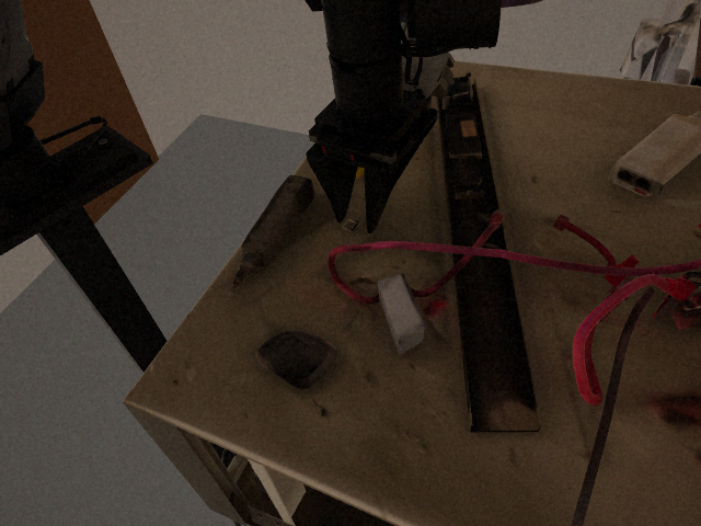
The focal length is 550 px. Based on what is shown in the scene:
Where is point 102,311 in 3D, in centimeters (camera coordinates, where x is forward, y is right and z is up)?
(70.5, -31.9, -6.3)

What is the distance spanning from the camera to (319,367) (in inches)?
16.31

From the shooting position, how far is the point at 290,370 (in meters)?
0.415

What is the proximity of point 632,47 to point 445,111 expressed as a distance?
1.201 metres

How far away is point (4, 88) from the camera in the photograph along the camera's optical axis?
461mm

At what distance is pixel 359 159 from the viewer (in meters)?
0.455

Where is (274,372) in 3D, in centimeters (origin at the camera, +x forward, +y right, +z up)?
(41.9, -5.8, -8.3)

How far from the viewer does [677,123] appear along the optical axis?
1.723 ft

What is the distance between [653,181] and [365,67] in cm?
28.0

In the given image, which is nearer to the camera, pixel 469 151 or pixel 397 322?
pixel 397 322

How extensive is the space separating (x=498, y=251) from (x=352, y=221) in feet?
0.541

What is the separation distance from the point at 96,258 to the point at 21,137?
0.172 metres

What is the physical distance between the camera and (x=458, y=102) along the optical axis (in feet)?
2.046

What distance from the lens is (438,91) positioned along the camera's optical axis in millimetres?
517

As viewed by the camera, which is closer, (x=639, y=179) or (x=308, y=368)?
(x=308, y=368)

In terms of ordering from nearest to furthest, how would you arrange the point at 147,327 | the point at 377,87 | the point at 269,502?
1. the point at 377,87
2. the point at 269,502
3. the point at 147,327

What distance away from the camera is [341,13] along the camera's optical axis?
0.385m
